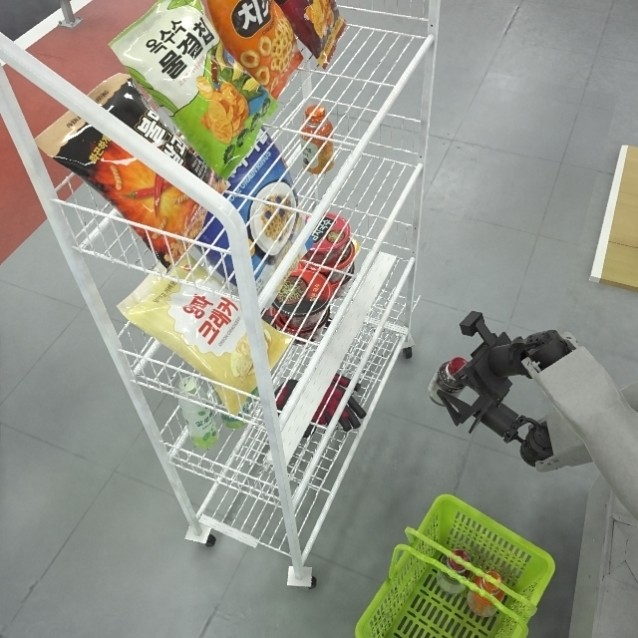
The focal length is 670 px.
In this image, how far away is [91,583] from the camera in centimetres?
147.3

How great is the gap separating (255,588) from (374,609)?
32.4 cm

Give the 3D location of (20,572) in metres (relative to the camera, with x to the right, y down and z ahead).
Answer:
(-0.670, 0.569, 1.494)

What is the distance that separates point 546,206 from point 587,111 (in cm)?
61.3

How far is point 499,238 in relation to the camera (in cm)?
212.9

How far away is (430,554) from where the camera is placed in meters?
1.449

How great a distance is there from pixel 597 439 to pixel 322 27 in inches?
30.28

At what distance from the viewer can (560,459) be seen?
1.231 meters

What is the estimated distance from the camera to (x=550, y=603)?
141.3 centimetres

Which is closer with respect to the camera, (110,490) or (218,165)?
(218,165)

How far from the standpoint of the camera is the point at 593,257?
81.14 inches

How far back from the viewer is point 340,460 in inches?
64.81

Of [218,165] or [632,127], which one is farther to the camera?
[632,127]

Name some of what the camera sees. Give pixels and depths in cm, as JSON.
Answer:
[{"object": "green snack bag", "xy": [217, 121], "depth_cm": 88.9}, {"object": "green basket", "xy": [533, 576], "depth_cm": 134.0}, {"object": "snack rack", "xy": [178, 180], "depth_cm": 62.9}]

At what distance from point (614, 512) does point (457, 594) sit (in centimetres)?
37.9

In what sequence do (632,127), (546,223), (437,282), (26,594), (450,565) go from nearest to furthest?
(450,565) → (26,594) → (437,282) → (546,223) → (632,127)

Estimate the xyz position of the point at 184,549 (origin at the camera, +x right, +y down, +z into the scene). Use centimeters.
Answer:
(-30.5, 52.5, 151.5)

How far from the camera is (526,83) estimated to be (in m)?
2.703
